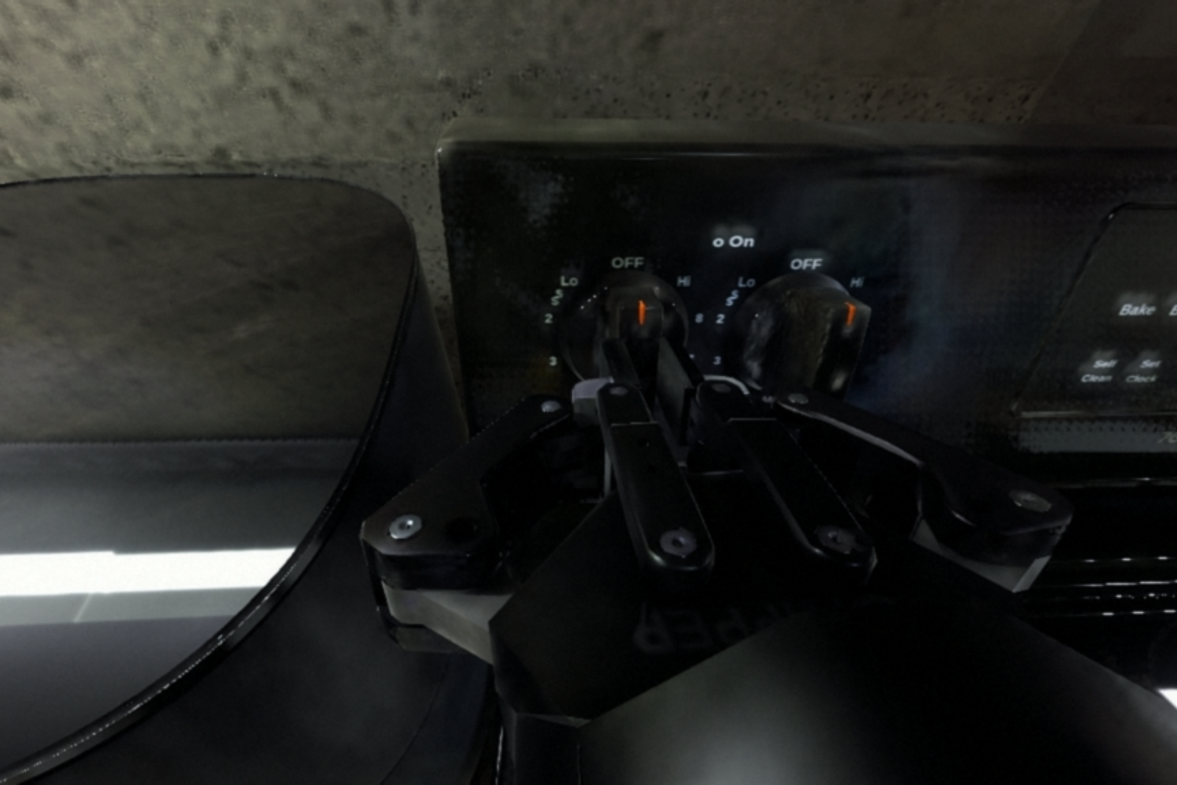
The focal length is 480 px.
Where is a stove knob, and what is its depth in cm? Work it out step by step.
Location: (823, 346)
Edge pixels: (734, 316), (859, 354)
Span in pixels = √((859 - 734)² + (354 - 316)²) = 131 px
Actual span ≈ 4.9 cm
Distance = focal length · actual span / span in pixels = 480 · 4.9 / 131 = 18.0 cm
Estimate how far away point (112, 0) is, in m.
0.21
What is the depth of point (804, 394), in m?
0.12
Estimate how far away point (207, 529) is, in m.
0.12
